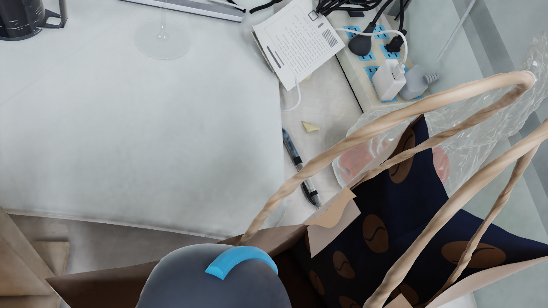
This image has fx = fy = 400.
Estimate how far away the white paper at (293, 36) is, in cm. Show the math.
Physical size: about 9.8 cm
Endpoints: (276, 12), (316, 69)
Size in pixels = sqrt((316 - 276)^2 + (69 - 12)^2) = 70 px
Distance from the camera = focal length * physical size / size in pixels = 400 * 9.8 / 70 = 56.0 cm
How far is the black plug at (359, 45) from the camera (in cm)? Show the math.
Physical size: about 3.7 cm
Endpoints: (348, 44), (371, 46)
Size in pixels = sqrt((371 - 348)^2 + (46 - 44)^2) = 23 px
Distance from the camera = focal length * physical size / size in pixels = 400 * 3.7 / 23 = 64.3 cm
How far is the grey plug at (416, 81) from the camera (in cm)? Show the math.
Physical size: about 3.9 cm
Endpoints: (407, 71), (424, 90)
Size in pixels = sqrt((424 - 407)^2 + (90 - 71)^2) = 25 px
Distance from the camera = focal length * physical size / size in pixels = 400 * 3.9 / 25 = 62.4 cm
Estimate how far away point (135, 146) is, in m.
0.43
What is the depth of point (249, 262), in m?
0.10
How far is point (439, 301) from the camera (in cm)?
19.2
